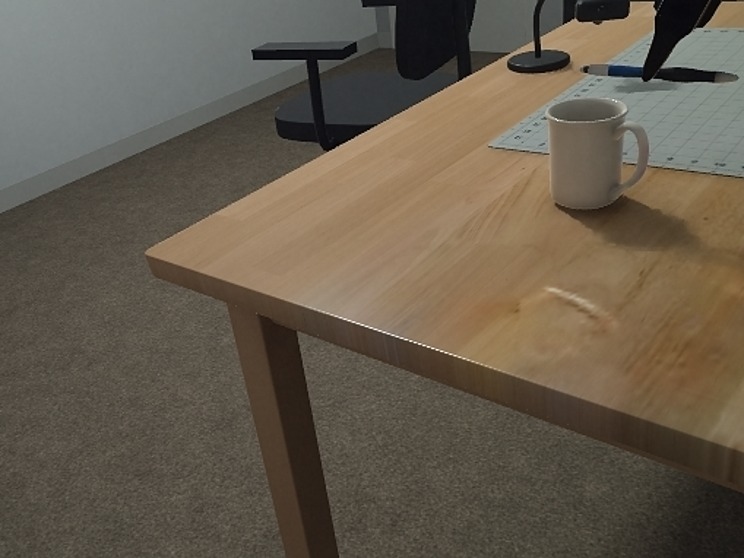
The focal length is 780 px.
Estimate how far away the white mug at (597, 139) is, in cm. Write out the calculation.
True span: about 11.4 cm
Edges: (595, 97), (601, 207)
Apparent span = sqrt((601 - 595)^2 + (207 - 97)^2) = 110 px
Depth = focal length * true span / apparent span = 780 * 11.4 / 110 = 80.8 cm
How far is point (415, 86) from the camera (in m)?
2.19
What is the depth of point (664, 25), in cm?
64.6
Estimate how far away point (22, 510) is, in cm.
160.0
